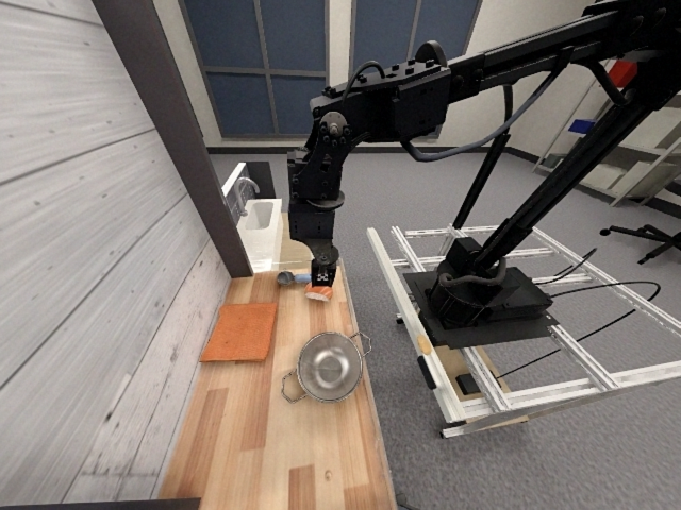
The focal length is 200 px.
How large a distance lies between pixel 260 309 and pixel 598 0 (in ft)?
1.724

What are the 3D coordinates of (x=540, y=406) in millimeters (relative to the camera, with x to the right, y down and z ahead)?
(421, 320, 420)

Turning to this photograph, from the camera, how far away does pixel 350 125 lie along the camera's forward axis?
13.8cm

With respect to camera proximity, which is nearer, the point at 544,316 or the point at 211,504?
the point at 211,504

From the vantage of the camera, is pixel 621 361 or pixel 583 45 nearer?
pixel 583 45

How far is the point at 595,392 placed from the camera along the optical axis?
0.318 metres

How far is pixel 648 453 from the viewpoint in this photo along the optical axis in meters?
0.697

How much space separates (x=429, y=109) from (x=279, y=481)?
38.5 centimetres

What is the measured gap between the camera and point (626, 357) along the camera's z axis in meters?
0.942

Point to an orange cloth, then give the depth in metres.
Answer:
(250, 334), 0.341 metres

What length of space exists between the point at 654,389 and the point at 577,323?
309mm

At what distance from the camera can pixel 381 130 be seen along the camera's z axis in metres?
0.149

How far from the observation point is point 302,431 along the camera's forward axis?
258 millimetres

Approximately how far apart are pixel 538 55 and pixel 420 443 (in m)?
0.984

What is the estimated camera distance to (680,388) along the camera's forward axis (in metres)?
0.852

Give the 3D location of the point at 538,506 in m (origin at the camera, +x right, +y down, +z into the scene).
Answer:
(0.599, 0.760, 0.601)

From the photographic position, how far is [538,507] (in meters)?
0.599

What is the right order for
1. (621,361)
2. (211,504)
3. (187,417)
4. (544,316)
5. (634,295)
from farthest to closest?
(621,361) > (634,295) > (544,316) > (187,417) > (211,504)

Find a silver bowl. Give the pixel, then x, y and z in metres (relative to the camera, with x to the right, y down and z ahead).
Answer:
[334, 367], at (-0.009, 0.178, 0.316)
